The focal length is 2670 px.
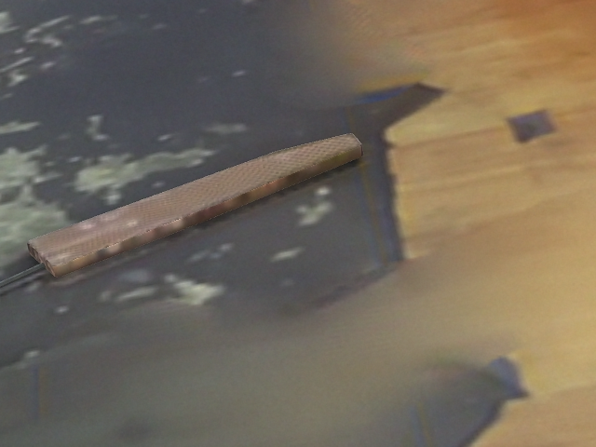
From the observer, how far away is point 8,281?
0.54 metres

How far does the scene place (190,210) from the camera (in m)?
0.55

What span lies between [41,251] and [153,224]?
0.077 feet

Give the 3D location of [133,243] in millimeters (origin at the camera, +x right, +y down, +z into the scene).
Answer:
(-34, 4, 546)

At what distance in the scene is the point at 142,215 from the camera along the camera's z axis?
55.3 centimetres

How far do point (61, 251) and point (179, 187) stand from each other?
31 mm

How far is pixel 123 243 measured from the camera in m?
0.55

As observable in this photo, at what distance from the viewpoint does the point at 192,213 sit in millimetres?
550

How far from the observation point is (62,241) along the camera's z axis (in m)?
0.55

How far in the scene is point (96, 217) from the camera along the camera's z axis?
1.821 feet

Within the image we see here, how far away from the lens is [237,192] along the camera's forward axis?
55.5 cm

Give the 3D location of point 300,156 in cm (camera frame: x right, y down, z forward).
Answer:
(0.0, -1.4, 56.4)

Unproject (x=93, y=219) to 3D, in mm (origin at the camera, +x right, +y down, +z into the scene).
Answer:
(-42, -1, 555)

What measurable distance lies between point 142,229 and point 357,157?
5.0 cm

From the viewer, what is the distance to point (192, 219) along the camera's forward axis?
0.55 metres
